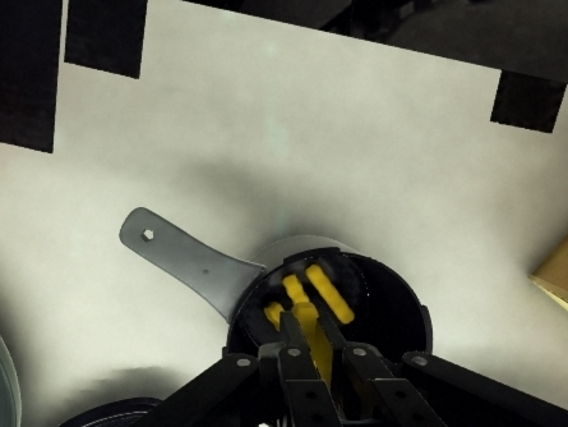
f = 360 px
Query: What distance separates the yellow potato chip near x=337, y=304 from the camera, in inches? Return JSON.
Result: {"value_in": 10.2}
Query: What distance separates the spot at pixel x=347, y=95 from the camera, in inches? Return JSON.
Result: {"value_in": 10.5}
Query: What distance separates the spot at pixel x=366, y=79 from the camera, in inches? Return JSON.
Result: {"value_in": 10.5}
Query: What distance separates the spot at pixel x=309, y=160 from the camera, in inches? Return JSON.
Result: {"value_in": 10.5}
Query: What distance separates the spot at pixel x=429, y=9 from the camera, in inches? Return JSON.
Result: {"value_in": 41.7}
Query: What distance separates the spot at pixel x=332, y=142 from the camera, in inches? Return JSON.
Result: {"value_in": 10.5}
